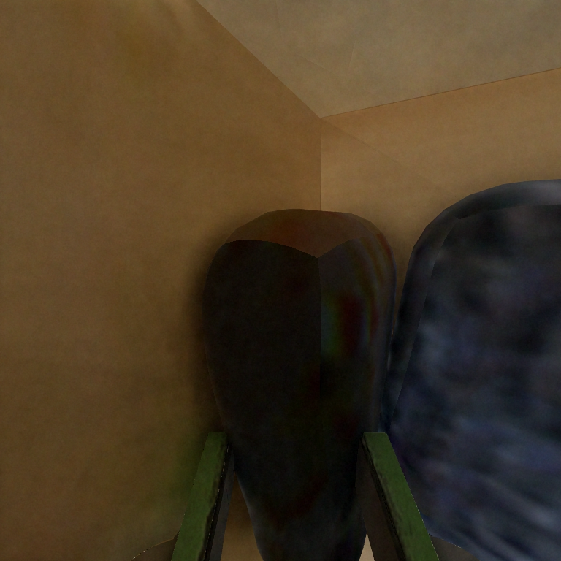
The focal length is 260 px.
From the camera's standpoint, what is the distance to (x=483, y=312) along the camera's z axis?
0.078 meters

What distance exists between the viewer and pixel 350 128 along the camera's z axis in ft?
0.475

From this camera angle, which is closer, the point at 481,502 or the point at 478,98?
the point at 481,502

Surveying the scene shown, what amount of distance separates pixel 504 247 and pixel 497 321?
21 millimetres

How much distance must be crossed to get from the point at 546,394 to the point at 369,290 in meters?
0.060

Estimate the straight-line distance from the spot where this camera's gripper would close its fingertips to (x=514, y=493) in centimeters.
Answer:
7.5

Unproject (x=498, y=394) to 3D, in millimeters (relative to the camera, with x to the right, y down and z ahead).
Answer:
(67, 35, 81)

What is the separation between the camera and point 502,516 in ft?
0.306

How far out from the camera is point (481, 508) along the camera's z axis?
0.317ft

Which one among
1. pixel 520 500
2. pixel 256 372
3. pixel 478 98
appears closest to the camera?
pixel 256 372

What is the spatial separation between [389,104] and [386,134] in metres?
0.013

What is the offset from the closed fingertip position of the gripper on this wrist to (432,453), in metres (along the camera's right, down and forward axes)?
(0.053, 0.008, 0.013)

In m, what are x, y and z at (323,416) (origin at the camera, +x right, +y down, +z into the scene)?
(0.011, 0.034, 0.066)

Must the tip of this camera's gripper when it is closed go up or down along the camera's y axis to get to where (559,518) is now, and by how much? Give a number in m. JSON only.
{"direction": "down", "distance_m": 0.018}

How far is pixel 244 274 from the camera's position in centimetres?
6.1

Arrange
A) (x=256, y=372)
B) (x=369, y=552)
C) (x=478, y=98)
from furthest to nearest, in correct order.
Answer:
(x=369, y=552), (x=478, y=98), (x=256, y=372)

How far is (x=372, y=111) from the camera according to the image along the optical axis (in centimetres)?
13.8

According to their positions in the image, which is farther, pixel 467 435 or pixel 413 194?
pixel 413 194

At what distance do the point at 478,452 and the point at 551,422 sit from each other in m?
0.025

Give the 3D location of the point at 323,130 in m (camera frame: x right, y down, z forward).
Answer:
(0.025, -0.086, 0.152)

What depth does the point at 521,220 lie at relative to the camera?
73 millimetres

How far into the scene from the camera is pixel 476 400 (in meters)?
0.085

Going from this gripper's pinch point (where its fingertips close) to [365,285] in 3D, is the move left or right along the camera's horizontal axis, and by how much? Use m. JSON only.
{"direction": "right", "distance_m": 0.018}

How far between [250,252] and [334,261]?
20 mm

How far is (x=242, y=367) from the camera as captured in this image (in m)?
0.061

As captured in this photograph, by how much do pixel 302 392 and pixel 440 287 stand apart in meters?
0.059

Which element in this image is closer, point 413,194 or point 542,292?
point 542,292
